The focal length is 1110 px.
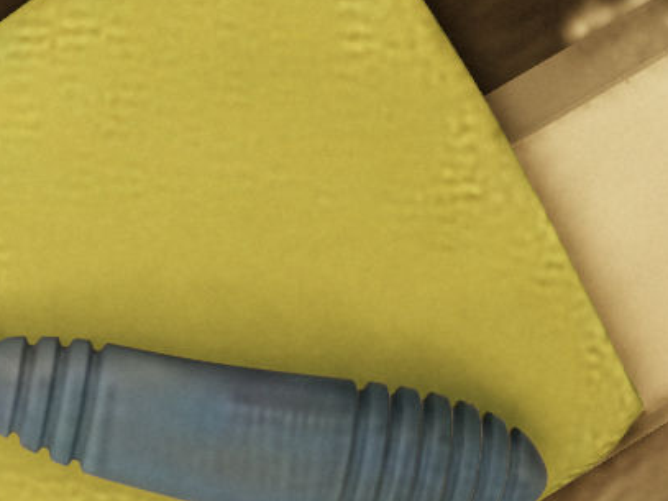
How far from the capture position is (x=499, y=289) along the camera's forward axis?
0.171 meters

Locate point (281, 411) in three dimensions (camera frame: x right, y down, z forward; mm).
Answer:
(-7, 22, 152)

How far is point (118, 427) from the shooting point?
15.1 centimetres

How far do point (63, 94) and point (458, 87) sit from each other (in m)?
0.060

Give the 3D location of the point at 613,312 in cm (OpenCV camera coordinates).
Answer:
(4.5, 1.0, 18.2)

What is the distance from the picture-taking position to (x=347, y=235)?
16.9cm

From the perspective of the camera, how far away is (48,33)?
167mm

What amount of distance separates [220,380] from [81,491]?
0.030 meters

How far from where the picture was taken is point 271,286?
167 millimetres

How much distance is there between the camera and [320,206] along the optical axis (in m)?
0.169

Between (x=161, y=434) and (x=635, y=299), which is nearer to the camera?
(x=161, y=434)

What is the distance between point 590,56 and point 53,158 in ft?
0.284

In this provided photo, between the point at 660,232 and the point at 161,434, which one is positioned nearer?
the point at 161,434

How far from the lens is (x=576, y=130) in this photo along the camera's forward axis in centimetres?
18.4

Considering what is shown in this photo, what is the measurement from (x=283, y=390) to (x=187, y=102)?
0.047 m

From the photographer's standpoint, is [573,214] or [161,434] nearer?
[161,434]

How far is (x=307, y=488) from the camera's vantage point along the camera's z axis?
6.02 inches

